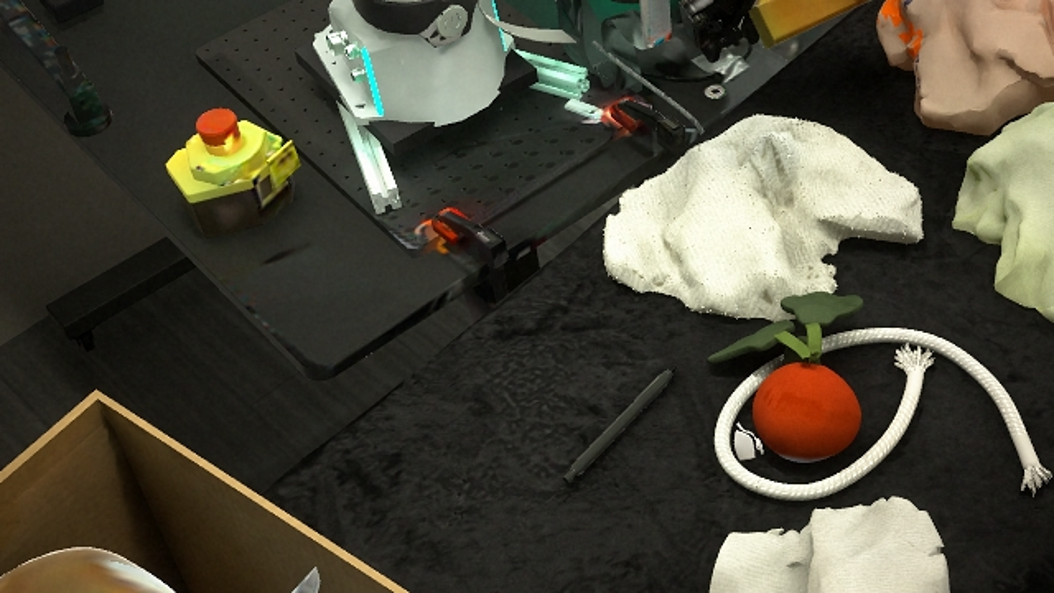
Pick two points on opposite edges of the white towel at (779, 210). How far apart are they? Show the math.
Real size ≈ 23.3 cm
Opposite edges: (650, 291), (869, 155)
Size in the image = √((869 − 650)² + (291 − 155)²) = 258 px
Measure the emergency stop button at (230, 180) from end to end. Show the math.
Real size ≈ 11.6 cm
Opposite edges: (197, 227), (266, 130)
Size in the image = √((266 − 197)² + (227 − 130)²) = 119 px
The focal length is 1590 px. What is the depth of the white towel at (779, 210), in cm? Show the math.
Distance from the camera = focal length × real size / size in the image = 1590 × 23.3 / 258 = 143.6 cm
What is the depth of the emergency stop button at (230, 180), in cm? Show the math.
Distance from the camera = focal length × real size / size in the image = 1590 × 11.6 / 119 = 155.0 cm
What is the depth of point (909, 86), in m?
1.537
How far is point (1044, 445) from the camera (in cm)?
122.8
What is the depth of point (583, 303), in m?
1.389
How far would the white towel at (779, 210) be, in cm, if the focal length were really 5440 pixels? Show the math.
Distance from the camera = focal length × real size / size in the image = 5440 × 23.3 / 258 = 491.3 cm
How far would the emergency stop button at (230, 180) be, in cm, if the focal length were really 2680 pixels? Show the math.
Distance from the camera = focal length × real size / size in the image = 2680 × 11.6 / 119 = 261.2 cm
